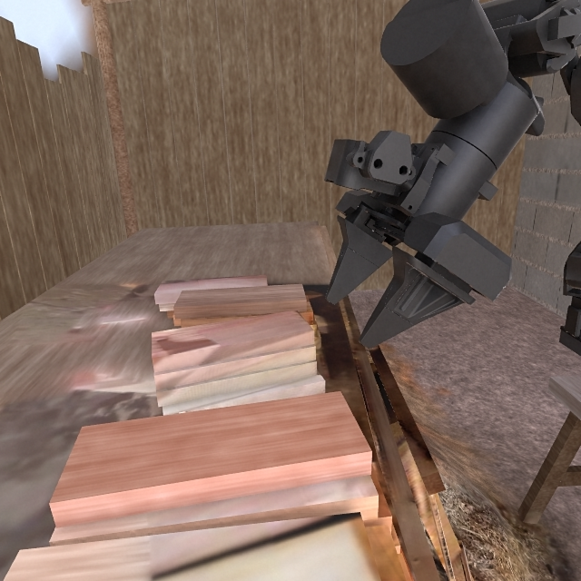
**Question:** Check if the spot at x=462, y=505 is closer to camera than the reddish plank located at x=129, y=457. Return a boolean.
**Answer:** False

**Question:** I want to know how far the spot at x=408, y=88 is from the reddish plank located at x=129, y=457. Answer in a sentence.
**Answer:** The distance is about 0.302m.

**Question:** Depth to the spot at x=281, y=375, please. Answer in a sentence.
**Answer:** The spot at x=281, y=375 sits about 0.544m away.

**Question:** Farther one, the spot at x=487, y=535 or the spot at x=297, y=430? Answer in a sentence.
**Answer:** The spot at x=487, y=535 sits farther back.

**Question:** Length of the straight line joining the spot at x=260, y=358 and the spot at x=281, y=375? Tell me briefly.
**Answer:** ~0.037m

